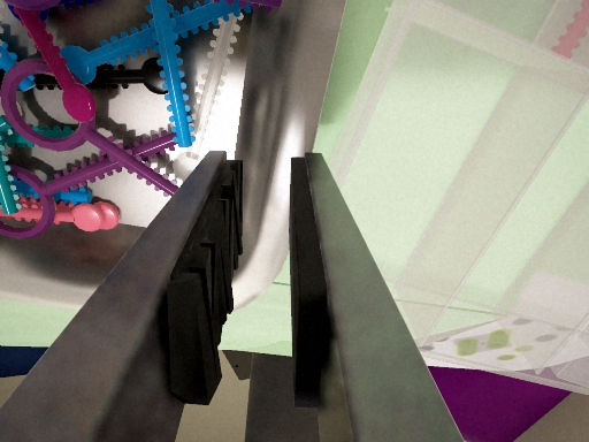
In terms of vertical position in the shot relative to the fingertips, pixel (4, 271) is further down.
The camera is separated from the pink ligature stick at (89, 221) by 0.13 meters.
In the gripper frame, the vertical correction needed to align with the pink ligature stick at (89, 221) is 0.03 meters down.
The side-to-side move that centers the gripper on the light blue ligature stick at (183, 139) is 0.03 meters left.
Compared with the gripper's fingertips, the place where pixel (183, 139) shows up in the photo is higher.
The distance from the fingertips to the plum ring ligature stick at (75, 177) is 0.08 meters.
